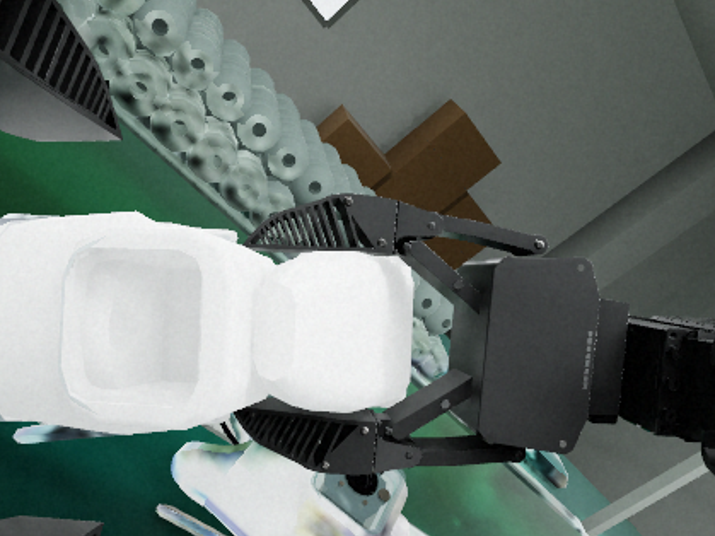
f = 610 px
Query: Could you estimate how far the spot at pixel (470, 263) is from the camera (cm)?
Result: about 28.2 cm
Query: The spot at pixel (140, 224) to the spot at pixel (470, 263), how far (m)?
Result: about 0.144 m
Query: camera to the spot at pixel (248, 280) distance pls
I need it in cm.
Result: about 19.9 cm
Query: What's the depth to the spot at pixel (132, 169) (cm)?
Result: about 74.0 cm
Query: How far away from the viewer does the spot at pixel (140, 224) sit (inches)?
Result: about 9.2 in
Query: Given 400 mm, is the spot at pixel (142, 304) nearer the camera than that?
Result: yes
